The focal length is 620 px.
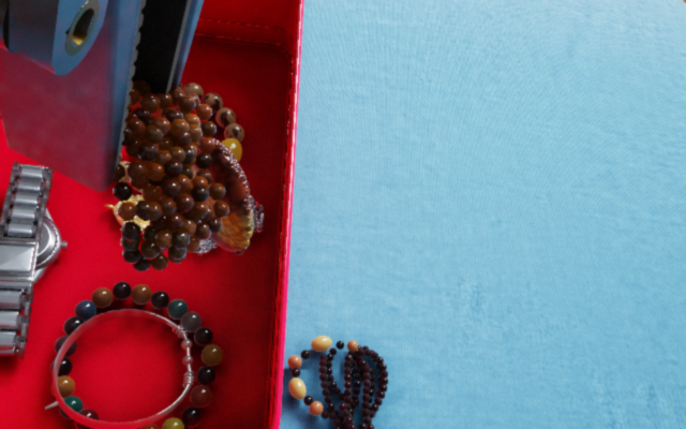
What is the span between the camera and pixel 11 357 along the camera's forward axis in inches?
9.61

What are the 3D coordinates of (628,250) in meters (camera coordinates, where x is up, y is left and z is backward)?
(-0.018, -0.145, -0.317)

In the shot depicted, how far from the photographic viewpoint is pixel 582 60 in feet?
1.299

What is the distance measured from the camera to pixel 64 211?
0.283 m

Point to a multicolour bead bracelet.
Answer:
(102,296)

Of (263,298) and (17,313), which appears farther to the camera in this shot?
(263,298)

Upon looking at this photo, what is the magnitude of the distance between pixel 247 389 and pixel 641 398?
171 millimetres

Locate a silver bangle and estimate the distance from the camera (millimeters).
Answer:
(80, 329), 242 millimeters

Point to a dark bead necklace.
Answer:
(299, 386)

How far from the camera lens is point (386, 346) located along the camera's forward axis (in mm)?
270

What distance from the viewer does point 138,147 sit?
0.133 meters

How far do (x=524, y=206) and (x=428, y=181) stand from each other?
5.2 centimetres

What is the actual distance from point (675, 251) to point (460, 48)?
6.66 inches

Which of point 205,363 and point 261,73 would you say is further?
point 261,73

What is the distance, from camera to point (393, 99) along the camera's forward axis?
13.91 inches

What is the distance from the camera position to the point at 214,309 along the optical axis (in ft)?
0.876

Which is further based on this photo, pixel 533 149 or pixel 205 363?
pixel 533 149

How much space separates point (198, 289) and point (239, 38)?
0.523ft

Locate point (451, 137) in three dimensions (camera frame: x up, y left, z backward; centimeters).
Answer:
(4.2, -6.0, -34.3)

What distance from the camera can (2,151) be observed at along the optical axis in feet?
0.972
